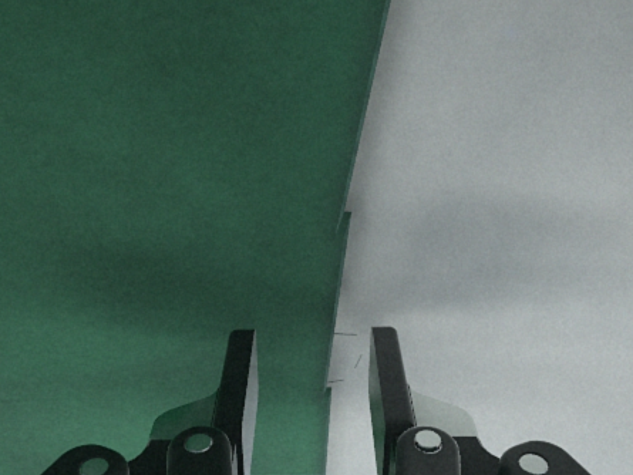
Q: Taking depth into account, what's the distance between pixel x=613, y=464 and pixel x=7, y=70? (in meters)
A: 0.254 meters
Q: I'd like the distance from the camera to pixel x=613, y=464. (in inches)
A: 10.7 inches
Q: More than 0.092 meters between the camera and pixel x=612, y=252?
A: Yes
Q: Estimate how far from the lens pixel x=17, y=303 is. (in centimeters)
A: 17.4 centimeters
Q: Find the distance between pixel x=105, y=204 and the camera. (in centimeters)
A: 14.8 centimeters
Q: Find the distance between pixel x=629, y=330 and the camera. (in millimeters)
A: 198 millimeters
